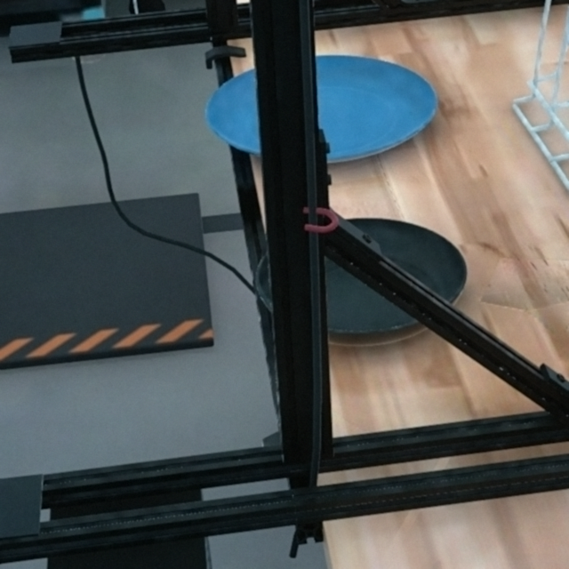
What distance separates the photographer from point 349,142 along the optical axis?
5.185 feet

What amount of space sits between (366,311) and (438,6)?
26.98 inches

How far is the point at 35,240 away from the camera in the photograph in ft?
9.74

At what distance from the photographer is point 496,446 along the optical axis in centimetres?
113.5

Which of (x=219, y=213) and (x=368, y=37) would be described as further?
(x=219, y=213)

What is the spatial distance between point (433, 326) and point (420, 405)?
15.0 centimetres

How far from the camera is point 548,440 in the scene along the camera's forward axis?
1138 millimetres

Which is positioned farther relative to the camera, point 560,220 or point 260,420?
point 260,420

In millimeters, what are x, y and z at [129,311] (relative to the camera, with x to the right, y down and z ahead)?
(-297, 52, 2727)

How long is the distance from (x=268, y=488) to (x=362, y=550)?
1263 millimetres

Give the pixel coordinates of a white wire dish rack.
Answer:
[562, 55]

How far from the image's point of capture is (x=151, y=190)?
10.354 feet

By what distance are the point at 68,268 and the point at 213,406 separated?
1.798 ft

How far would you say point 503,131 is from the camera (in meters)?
1.59

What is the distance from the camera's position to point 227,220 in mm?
3025

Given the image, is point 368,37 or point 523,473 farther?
point 368,37

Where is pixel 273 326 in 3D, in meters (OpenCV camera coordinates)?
(-0.008, 0.031, 1.046)

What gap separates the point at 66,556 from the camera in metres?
1.07
